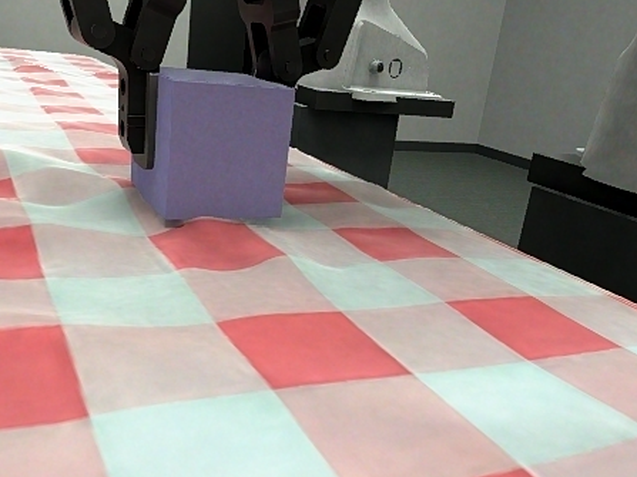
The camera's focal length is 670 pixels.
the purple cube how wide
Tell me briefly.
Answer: I'd estimate 2.1 inches.
